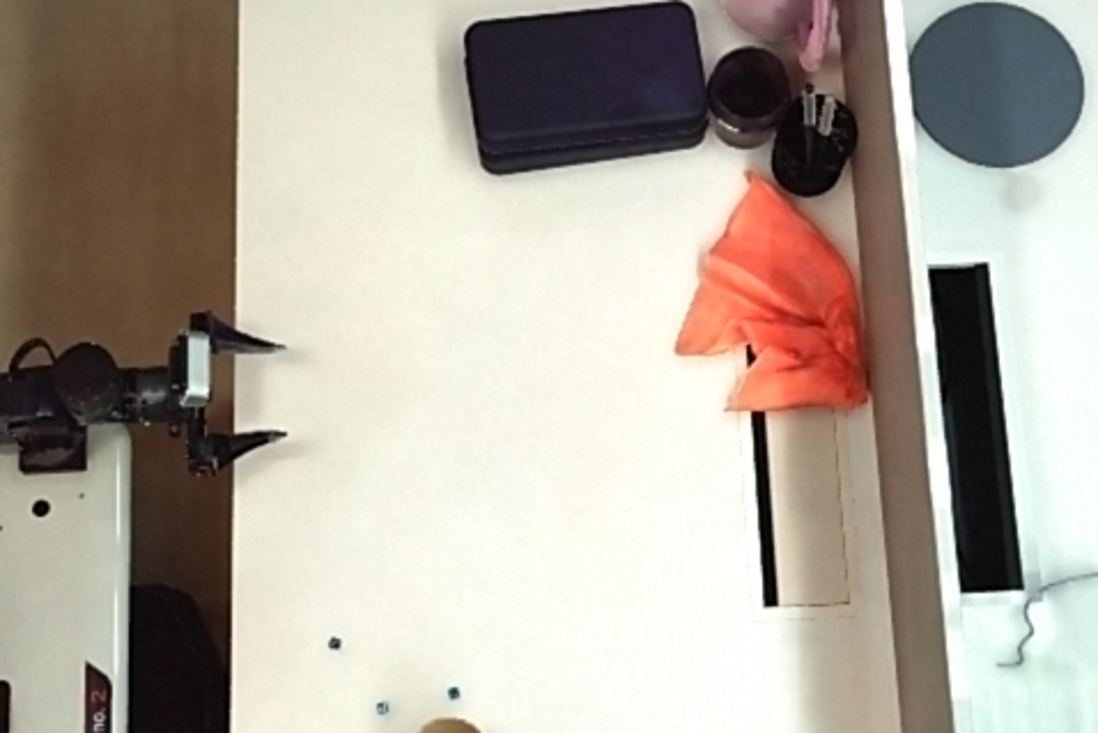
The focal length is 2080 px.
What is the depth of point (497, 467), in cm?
225.2
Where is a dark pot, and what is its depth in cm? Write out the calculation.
Position in the image: (738, 88)
Opposite edges: (748, 45), (748, 149)
Apparent size = 149 - 45 = 104 px
Physical size: about 12.0 cm
Distance from the camera = focal length * physical size / apparent size = 2080 * 12.0 / 104 = 240.0 cm
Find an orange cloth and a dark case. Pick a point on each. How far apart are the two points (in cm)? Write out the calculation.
Orange cloth: at (770, 292), depth: about 230.4 cm
Dark case: at (621, 67), depth: about 231.7 cm
Offset in the image plane: about 30.1 cm
Depth offset = 231.7 - 230.4 = 1.3 cm
Distance = sqrt(offset in the image plane^2 + depth offset^2) = sqrt(30.1^2 + 1.3^2) = 30.1 cm
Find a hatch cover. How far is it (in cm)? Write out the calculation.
Position in the image: (807, 573)
Opposite edges: (799, 407), (813, 603)
Apparent size = sqrt((813 - 799)^2 + (603 - 407)^2) = 196 px
Physical size: about 21.7 cm
Distance from the camera = focal length * physical size / apparent size = 2080 * 21.7 / 196 = 230.3 cm
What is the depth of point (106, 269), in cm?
306.7
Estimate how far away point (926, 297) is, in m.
1.98
